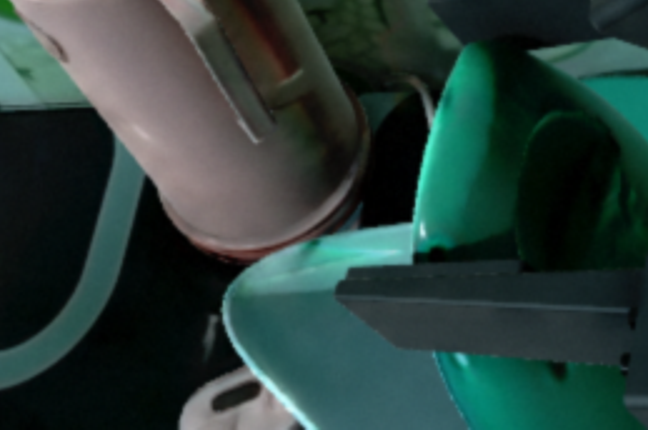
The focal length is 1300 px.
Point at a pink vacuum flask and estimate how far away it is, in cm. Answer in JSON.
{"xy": [216, 123], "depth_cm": 57.6}
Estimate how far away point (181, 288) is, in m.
0.672
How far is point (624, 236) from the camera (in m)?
0.290
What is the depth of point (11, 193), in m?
0.737
